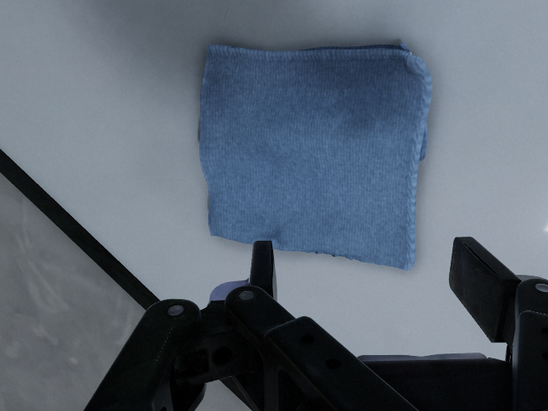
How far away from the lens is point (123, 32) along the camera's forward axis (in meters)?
0.313

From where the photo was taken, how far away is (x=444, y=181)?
272mm

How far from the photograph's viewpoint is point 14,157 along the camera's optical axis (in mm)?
391

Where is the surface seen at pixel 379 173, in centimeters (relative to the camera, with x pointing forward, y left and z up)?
(27.3, -6.9, 2.1)

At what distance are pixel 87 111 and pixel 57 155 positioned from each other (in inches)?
2.18

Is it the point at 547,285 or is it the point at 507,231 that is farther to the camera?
the point at 507,231

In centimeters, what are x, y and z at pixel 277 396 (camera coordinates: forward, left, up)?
(9.5, -0.1, -4.3)

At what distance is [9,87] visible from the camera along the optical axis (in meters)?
0.365

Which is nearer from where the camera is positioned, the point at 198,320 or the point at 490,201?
the point at 198,320

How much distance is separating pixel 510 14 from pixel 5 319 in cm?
57.6

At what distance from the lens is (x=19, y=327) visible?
49.8cm

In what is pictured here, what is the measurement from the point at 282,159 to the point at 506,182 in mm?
145

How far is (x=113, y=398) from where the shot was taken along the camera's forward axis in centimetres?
8.2

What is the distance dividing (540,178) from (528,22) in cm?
9.1

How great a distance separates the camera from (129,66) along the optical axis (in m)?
0.321

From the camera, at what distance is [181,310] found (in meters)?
0.109
